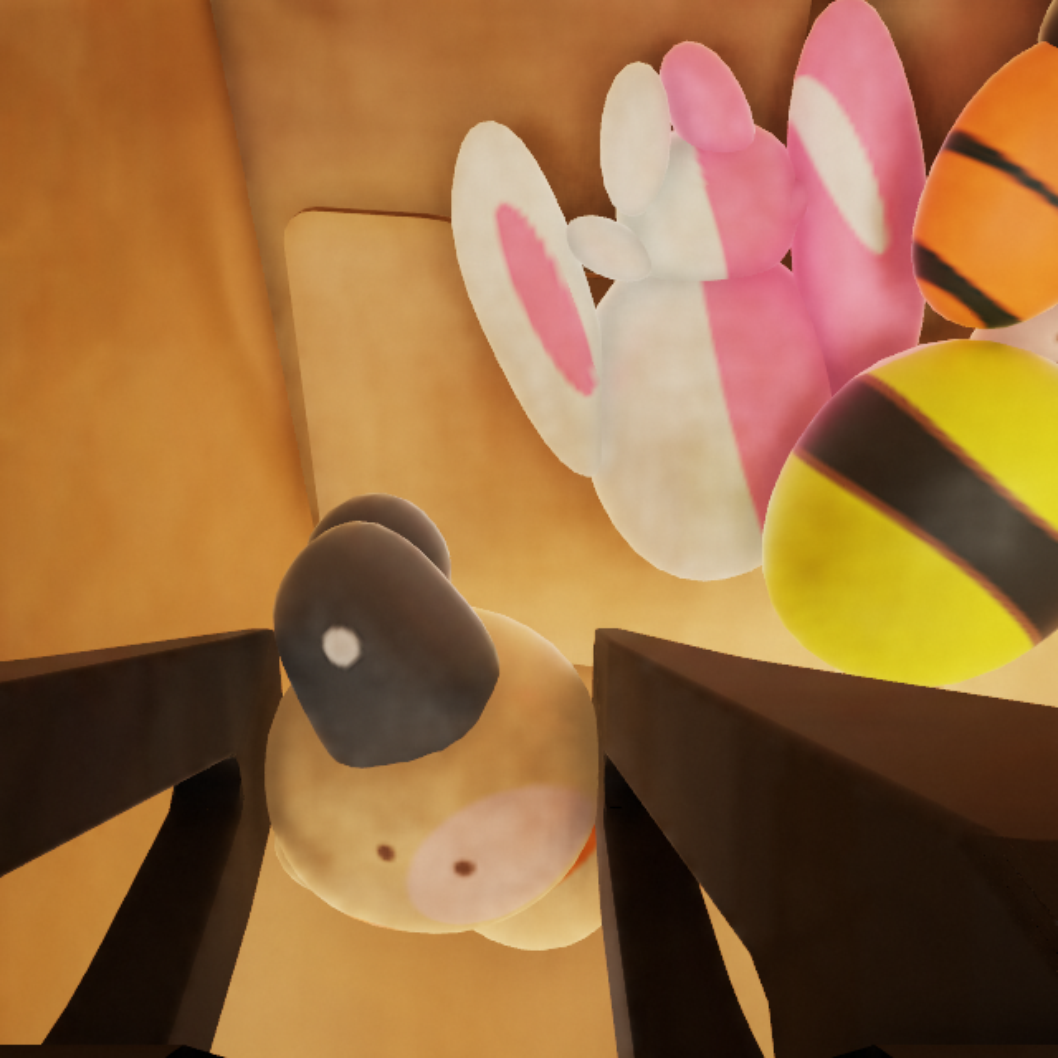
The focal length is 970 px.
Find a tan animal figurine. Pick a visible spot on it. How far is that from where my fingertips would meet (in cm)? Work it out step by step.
Where the fingertips would meet: at (437, 692), depth ≈ 9.6 cm
Tan animal figurine: at (455, 774), depth ≈ 7.8 cm
Ahead = object depth - fingertip depth = 7.8 - 9.6 = -1.8 cm
Right of the fingertips ≈ 0.3 cm
Down from the fingertips ≈ 0.4 cm
Straight-line distance = sqrt(ahead^2 + right^2 + down^2) = sqrt((-1.8)^2 + 0.3^2 + 0.4^2) = 1.9 cm
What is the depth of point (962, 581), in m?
0.089
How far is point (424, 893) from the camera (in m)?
0.080
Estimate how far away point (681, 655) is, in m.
0.063
